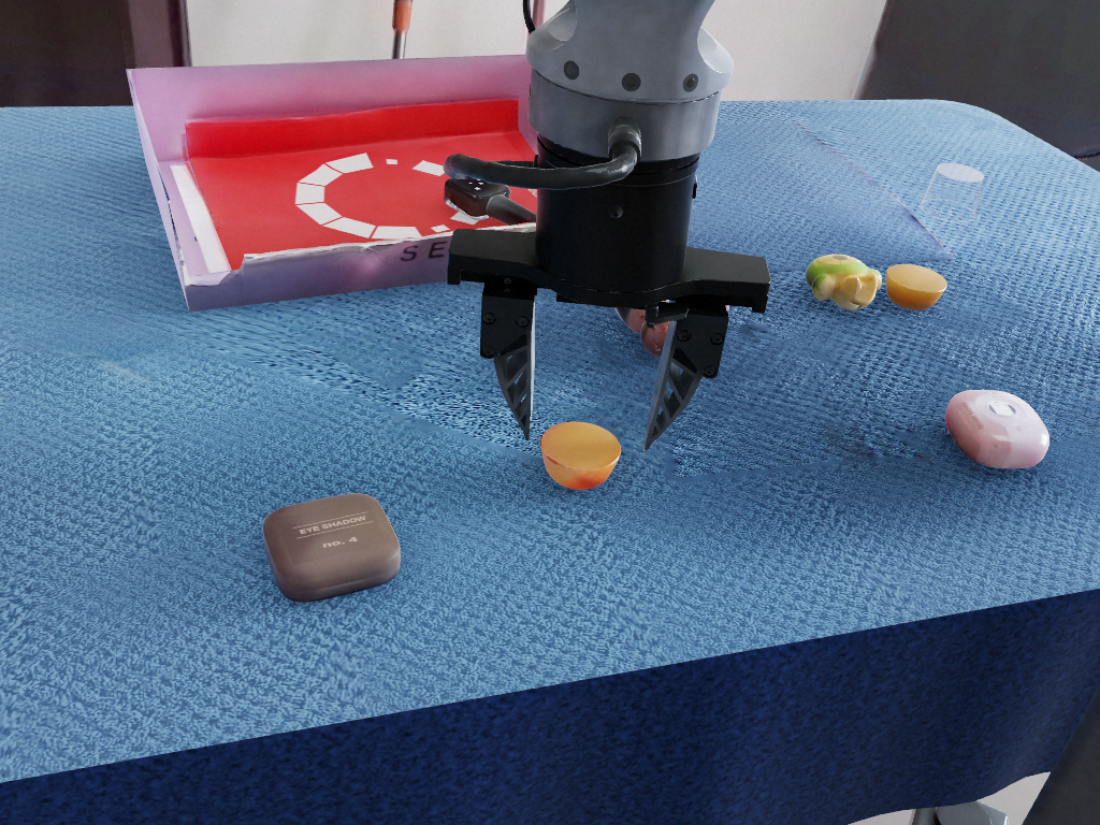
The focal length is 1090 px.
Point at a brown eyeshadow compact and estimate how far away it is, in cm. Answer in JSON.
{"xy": [352, 531], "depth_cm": 47.1}
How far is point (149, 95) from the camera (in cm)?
77.4
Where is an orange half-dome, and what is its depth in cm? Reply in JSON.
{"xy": [566, 454], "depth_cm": 52.9}
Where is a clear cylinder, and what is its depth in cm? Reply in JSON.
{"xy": [959, 182], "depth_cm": 83.8}
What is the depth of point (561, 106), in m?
0.42
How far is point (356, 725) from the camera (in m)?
0.41
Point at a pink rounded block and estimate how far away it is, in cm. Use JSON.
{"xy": [1013, 423], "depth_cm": 57.9}
